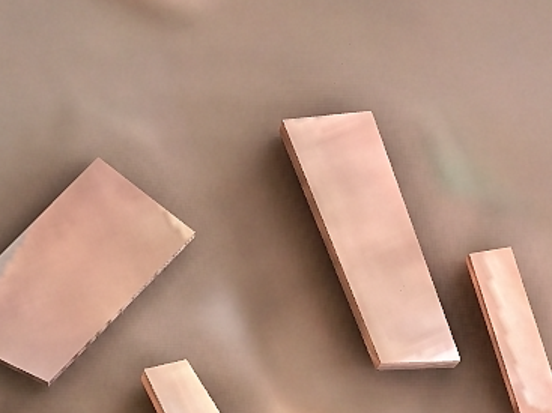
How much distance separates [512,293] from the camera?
20.07 inches

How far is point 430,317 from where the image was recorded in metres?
0.505

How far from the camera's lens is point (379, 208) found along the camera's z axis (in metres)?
0.508

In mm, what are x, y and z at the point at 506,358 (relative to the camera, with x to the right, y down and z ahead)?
(36, 24, 507)

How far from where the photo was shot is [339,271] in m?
0.510

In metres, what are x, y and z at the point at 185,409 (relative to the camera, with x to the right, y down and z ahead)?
(-0.014, 0.031, 0.495)

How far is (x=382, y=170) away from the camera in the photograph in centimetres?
51.0

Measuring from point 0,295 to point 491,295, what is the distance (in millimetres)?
77

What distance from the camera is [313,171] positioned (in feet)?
1.670

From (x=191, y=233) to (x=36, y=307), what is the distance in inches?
1.05

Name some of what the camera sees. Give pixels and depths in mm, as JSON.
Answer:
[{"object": "wood chip", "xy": [328, 164], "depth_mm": 509}]

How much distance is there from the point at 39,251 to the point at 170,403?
0.033m

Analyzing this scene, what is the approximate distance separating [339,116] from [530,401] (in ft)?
0.177

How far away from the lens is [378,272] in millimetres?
506

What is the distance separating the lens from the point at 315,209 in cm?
51.1
